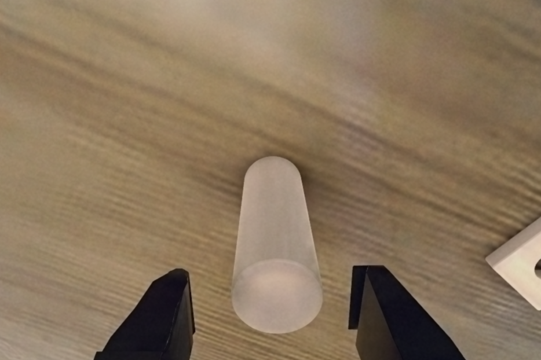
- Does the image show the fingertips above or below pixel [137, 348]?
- Above.
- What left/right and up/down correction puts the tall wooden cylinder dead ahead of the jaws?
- 0.4 cm to the right, 1.3 cm up.
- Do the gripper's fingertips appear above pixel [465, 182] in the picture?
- No.
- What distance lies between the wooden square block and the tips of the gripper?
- Approx. 16.0 cm.
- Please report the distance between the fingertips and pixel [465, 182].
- Approx. 13.4 cm.
